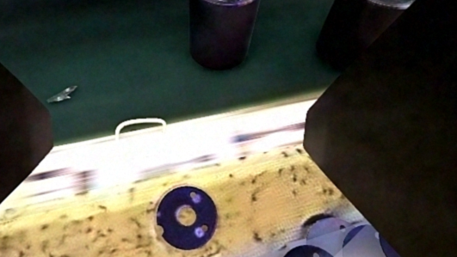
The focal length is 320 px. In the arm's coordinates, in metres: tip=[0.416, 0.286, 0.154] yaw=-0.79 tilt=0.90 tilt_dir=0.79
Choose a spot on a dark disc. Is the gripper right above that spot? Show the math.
Dark disc: at (196, 239)
Where the gripper would land: (182, 243)
Gap right in the picture ≈ 0.011 m
Gap up in the picture ≈ 0.003 m
Picture right, in the arm's axes = (cos(yaw), sin(yaw)) = (cos(-0.79), sin(-0.79)) = (0.704, -0.710)
Picture up, in the arm's axes = (-sin(yaw), cos(yaw)) = (0.710, 0.704)
Move = gap right * picture right + gap up * picture up = 0.011 * (0.704, -0.710) + 0.003 * (0.710, 0.704) = (0.010, -0.006) m
New position = tip + move = (0.416, 0.286) + (0.010, -0.006) = (0.426, 0.280) m
Distance to move = sqrt(0.010^2 + (-0.006)^2) = 0.012 m
Lined up (within 0.02 m)? 0.012 < 0.02, so yes
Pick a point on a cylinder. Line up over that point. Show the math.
Cylinder: at (230, 13)
Where the gripper would land: (182, 243)
Gap right in the picture ≈ 0.044 m
Gap up in the picture ≈ 0.185 m
Picture right, in the arm's axes = (cos(yaw), sin(yaw)) = (cos(-0.79), sin(-0.79)) = (0.704, -0.710)
Picture up, in the arm's axes = (-sin(yaw), cos(yaw)) = (0.710, 0.704)
Move = gap right * picture right + gap up * picture up = 0.044 * (0.704, -0.710) + 0.185 * (0.710, 0.704) = (0.162, 0.099) m
New position = tip + move = (0.416, 0.286) + (0.162, 0.099) = (0.578, 0.385) m
Distance to move = sqrt(0.162^2 + 0.099^2) = 0.190 m
Lined up already (within 0.02 m)? 0.190 >= 0.02, so no
